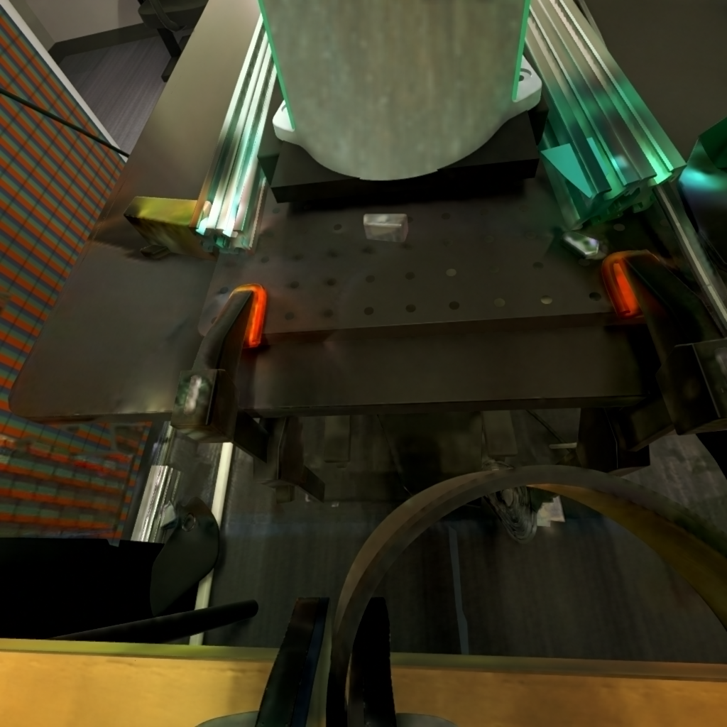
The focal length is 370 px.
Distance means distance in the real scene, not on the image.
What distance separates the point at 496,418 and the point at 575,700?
85.8cm

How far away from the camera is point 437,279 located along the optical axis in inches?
8.95

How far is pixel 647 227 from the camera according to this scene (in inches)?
8.68

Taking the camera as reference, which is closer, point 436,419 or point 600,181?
point 600,181

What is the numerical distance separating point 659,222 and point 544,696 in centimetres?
24.9

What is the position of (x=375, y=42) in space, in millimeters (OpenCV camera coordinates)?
(6, -158, 181)

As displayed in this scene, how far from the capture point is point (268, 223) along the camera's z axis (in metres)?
0.279

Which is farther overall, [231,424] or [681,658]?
[681,658]

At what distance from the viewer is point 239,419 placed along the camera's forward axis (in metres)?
0.214

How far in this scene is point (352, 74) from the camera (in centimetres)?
19.5

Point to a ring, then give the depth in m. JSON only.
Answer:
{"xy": [703, 540], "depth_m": 0.058}

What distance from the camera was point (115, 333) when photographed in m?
0.268

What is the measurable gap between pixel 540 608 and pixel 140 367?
964mm

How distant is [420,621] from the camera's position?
0.848 metres

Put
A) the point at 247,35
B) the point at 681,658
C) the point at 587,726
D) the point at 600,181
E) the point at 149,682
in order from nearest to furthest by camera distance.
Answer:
the point at 587,726
the point at 149,682
the point at 600,181
the point at 247,35
the point at 681,658

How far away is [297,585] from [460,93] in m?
1.032

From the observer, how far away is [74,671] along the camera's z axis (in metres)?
0.156

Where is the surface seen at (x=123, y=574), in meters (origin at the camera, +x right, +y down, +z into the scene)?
(-0.552, 0.485, 0.847)
